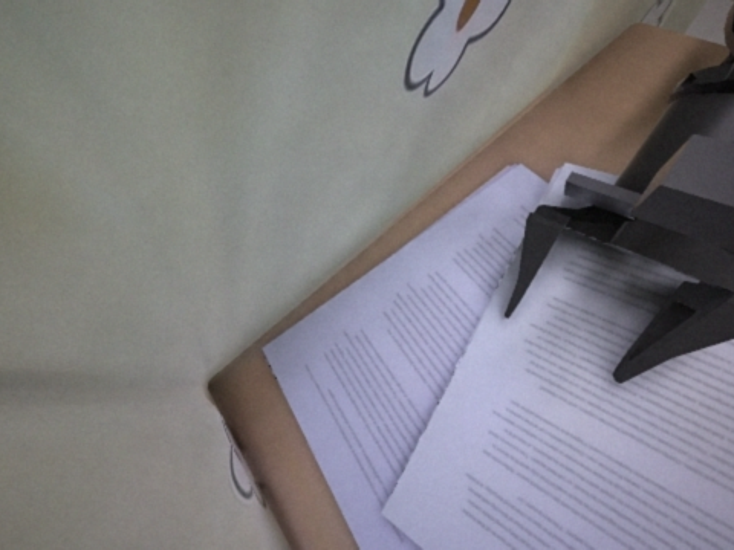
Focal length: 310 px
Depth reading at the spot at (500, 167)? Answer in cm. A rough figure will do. 31cm.
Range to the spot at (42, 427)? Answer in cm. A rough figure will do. 9cm.
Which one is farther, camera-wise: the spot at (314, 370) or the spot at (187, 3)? The spot at (314, 370).
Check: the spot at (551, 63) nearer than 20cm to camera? No.
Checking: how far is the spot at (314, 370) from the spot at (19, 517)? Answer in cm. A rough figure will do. 19cm.
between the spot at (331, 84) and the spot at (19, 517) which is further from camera The spot at (331, 84).
